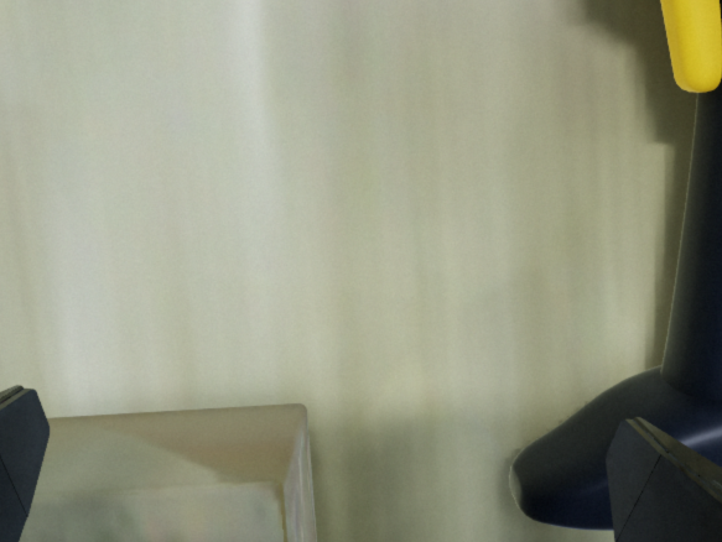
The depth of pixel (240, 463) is 21.0 cm.
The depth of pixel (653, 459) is 13.0 cm.
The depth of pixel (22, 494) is 14.2 cm.
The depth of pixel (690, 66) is 20.9 cm.
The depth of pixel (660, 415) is 21.7 cm.
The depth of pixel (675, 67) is 21.6 cm.
